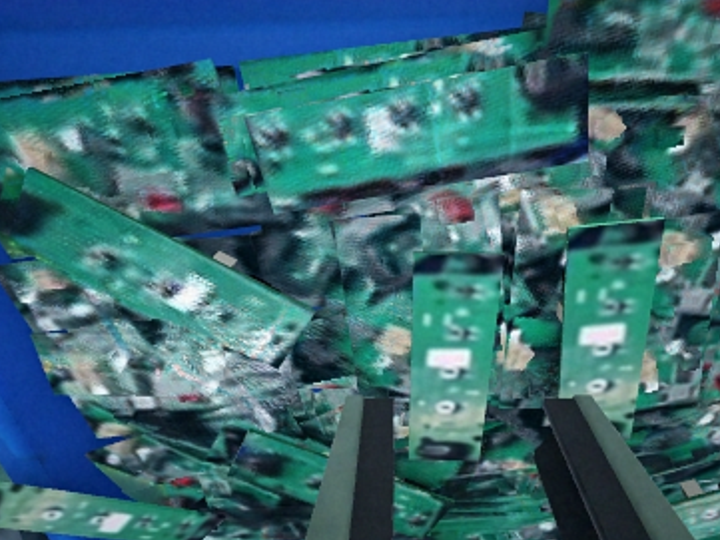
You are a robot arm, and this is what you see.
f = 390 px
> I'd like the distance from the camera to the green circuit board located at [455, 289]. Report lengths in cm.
Approx. 11.3cm
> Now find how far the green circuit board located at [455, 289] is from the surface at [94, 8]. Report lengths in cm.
Approx. 12.3cm
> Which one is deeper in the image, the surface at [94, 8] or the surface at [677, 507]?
The surface at [677, 507]
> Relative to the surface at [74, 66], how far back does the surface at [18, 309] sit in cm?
Approx. 2.3cm
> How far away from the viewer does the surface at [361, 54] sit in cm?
Approx. 10.7cm
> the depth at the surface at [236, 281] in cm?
Approx. 11.9cm
